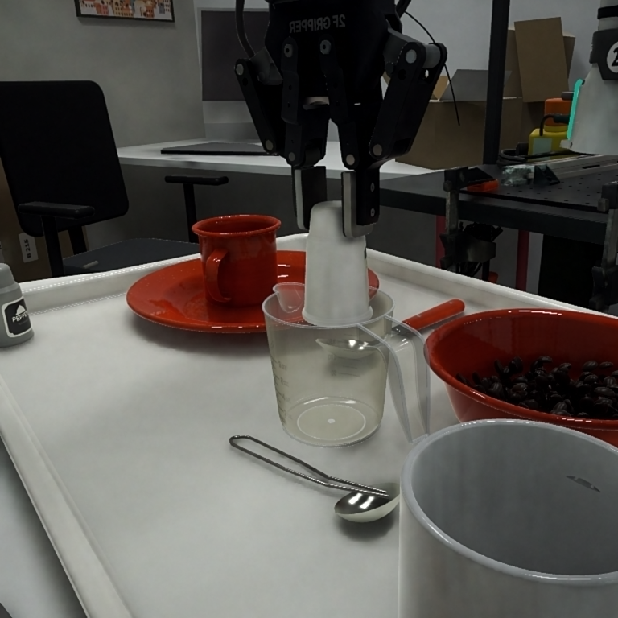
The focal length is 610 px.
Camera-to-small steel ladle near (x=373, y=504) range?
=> The camera sees the small steel ladle near (x=373, y=504) at a depth of 32.8 centimetres.
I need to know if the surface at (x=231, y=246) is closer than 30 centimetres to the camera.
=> No
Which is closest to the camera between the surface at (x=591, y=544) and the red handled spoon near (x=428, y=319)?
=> Measured from the camera, the closer of the surface at (x=591, y=544) and the red handled spoon near (x=428, y=319) is the surface at (x=591, y=544).
